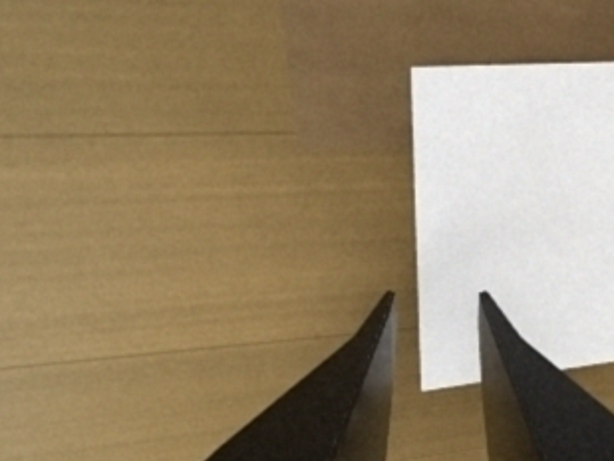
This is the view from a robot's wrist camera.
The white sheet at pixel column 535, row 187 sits 0.11 meters from the camera.
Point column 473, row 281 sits 0.13 meters from the camera.
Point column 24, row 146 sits 0.13 meters from the camera.
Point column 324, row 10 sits 0.10 meters from the camera.
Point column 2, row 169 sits 0.13 meters from the camera.
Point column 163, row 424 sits 0.17 meters from the camera.
